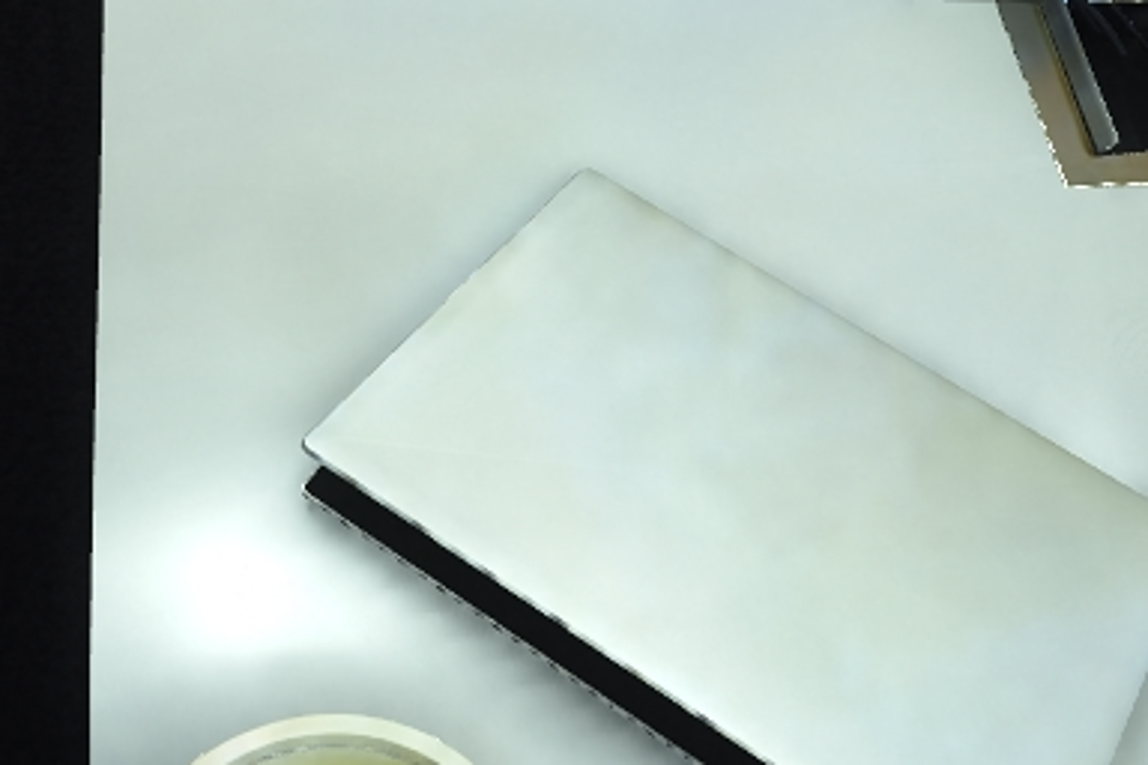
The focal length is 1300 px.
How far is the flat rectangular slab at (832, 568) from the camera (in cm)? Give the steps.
Real size ~ 34.4 cm
Edges: (443, 302), (1111, 760)
Size in pixels = sqrt((1111 - 443)**2 + (760 - 302)**2) = 810 px
Distance = focal length * real size / size in pixels = 1300 * 34.4 / 810 = 55.2 cm
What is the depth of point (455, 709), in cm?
54.4
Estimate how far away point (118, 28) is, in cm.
69.5
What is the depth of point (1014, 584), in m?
0.564
